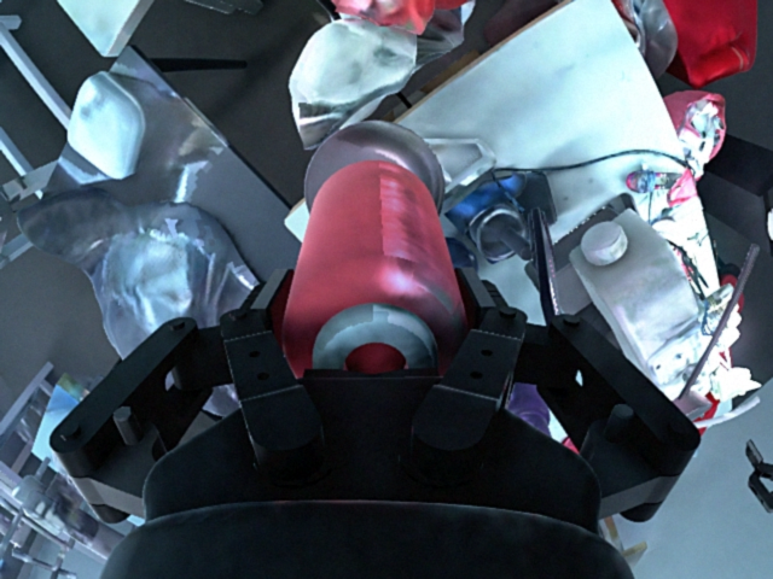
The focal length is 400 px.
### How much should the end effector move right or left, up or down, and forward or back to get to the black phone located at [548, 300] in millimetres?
right by 127, then down by 57, then forward by 109

